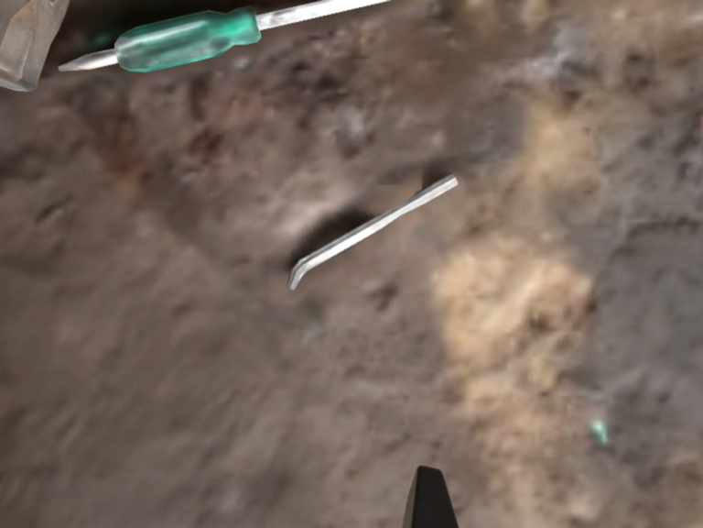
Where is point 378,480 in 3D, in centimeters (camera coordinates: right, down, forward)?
(1.1, 9.1, 44.8)

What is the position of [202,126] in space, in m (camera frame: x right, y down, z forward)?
(-0.064, -0.060, 0.459)

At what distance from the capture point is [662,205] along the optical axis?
455 millimetres

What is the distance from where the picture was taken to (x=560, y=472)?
44.6 cm

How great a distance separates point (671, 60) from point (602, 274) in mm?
97

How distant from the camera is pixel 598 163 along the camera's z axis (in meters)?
0.455

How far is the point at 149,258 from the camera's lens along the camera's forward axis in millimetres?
455

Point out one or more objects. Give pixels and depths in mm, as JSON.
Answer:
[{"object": "green screwdriver", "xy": [180, 45], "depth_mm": 445}]

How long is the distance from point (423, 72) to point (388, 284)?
93 mm

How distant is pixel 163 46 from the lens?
44.4 centimetres

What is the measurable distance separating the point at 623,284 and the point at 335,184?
130mm

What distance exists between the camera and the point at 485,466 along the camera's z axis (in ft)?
1.467

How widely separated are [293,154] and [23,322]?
0.136 meters

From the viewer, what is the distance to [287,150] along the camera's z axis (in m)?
0.457

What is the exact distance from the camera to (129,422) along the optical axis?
45.1 centimetres
